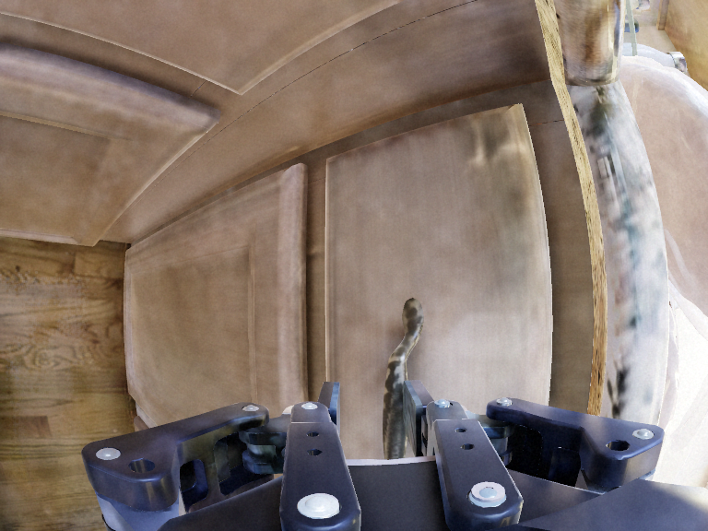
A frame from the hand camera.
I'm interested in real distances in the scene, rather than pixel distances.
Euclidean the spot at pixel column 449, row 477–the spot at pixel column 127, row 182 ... 11.8 in
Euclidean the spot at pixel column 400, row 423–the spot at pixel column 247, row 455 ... 3.0 in
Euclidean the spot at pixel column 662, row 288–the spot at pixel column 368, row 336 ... 5.9 in
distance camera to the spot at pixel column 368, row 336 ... 6.9 in
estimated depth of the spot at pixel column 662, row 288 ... 3.1 in
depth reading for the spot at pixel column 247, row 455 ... 3.2 in
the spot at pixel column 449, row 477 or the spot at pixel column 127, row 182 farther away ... the spot at pixel column 127, row 182
